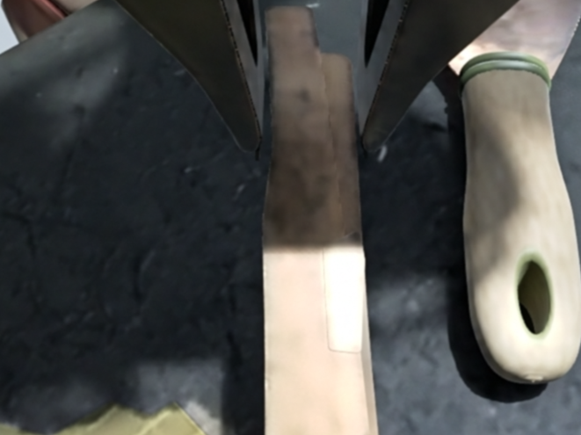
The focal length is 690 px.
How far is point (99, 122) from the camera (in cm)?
21.3
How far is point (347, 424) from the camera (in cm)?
12.0
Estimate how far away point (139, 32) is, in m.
0.232
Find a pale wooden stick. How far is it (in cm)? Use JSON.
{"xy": [308, 304], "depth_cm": 13.1}
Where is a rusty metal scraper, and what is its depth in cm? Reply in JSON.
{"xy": [506, 76], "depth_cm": 19.7}
